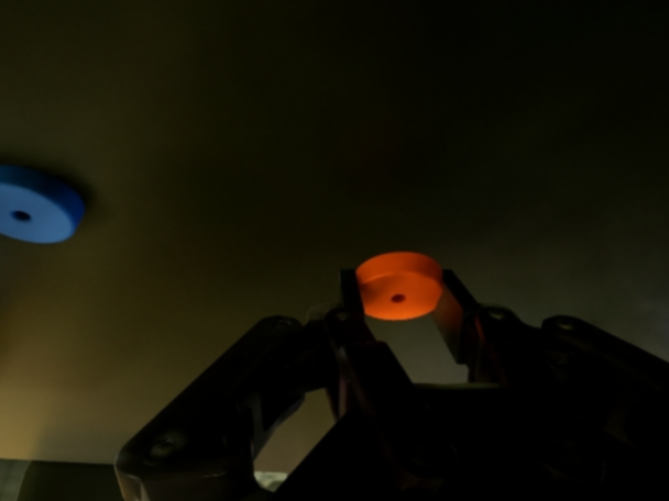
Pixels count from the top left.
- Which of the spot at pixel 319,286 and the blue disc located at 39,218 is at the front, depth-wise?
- The blue disc located at 39,218 is closer to the camera.
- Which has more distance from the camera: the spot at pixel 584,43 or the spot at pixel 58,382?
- I think the spot at pixel 58,382.
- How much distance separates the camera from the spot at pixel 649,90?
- It's 5.3 in away.
